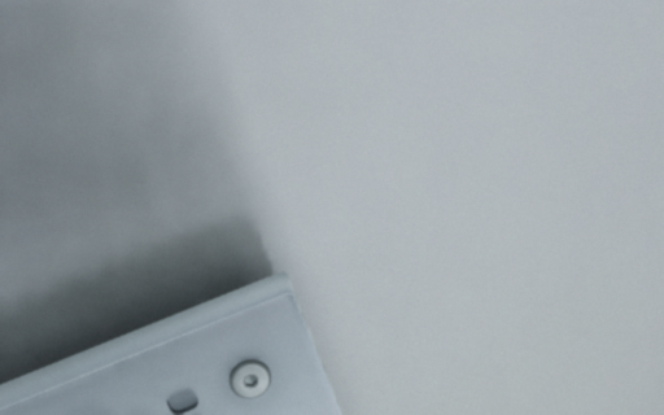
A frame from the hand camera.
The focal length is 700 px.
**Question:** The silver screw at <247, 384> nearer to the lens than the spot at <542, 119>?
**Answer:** yes

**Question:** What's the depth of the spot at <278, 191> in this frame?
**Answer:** 21.3 cm

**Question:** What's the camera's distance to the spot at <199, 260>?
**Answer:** 21.3 cm

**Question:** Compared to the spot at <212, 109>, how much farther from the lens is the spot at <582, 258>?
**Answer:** 3.8 cm

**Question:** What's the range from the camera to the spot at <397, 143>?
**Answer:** 21.6 cm

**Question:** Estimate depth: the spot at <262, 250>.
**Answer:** 21.7 cm

